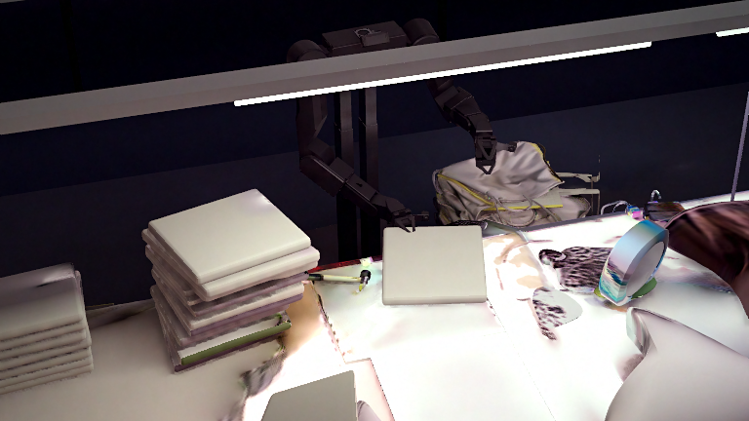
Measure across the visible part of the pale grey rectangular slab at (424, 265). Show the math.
Physical size ≈ 32.8 cm
Edges: (382, 266), (484, 264)
Size in the image = sqrt((484 - 382)^2 + (266 - 264)^2) = 102 px
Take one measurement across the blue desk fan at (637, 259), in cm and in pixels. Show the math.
Physical size ≈ 27.7 cm
Edges: (616, 304), (655, 222)
Size in the image = sqrt((655 - 616)^2 + (304 - 222)^2) = 91 px
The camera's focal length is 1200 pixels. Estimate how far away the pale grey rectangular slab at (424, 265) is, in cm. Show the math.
Depth = focal length * physical size / size in the image = 1200 * 32.8 / 102 = 385.9 cm
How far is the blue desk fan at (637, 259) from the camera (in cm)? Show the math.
Depth = focal length * physical size / size in the image = 1200 * 27.7 / 91 = 365.3 cm
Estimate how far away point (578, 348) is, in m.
3.56
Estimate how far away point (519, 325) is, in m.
3.67
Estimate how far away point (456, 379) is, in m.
3.47
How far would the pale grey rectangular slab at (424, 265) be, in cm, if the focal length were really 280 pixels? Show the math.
Depth = focal length * physical size / size in the image = 280 * 32.8 / 102 = 90.0 cm
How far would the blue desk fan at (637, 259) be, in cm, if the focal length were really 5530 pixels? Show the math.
Depth = focal length * physical size / size in the image = 5530 * 27.7 / 91 = 1683.3 cm
